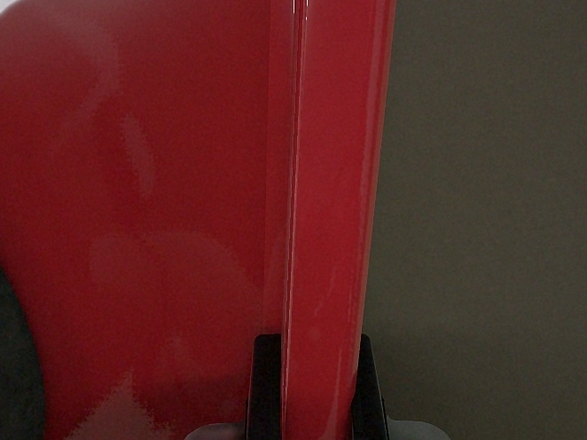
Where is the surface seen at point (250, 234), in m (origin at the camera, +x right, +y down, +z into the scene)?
(-0.010, 0.003, 0.153)

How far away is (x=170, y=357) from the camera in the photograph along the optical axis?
0.588 ft

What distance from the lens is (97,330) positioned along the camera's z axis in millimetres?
185

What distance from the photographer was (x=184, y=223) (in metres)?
0.16

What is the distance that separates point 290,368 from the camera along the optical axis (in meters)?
0.13

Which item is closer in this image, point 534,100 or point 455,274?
point 534,100

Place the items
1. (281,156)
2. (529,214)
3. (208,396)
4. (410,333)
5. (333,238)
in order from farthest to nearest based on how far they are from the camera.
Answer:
(410,333) > (529,214) > (208,396) > (281,156) > (333,238)

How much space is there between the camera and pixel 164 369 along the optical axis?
18.2cm

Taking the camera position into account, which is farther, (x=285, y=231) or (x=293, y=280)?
(x=285, y=231)

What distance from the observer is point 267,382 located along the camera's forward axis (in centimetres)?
13.6

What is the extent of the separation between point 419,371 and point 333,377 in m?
0.13

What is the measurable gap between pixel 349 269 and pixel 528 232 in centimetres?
12.0

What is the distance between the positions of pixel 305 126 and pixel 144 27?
56mm

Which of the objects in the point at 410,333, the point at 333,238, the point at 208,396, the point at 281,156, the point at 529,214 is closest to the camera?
the point at 333,238

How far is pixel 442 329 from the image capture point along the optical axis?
0.24 m

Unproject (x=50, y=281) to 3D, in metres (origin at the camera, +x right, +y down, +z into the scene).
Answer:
(-0.068, 0.017, 0.183)

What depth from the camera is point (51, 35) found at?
0.489 ft

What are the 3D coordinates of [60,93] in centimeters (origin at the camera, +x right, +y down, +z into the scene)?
(-5.5, -3.0, 15.5)

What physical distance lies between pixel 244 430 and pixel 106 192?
0.228 feet

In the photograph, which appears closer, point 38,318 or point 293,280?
point 293,280

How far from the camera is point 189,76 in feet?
0.46

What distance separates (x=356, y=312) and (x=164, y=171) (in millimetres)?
62

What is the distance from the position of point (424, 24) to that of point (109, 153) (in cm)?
10.2
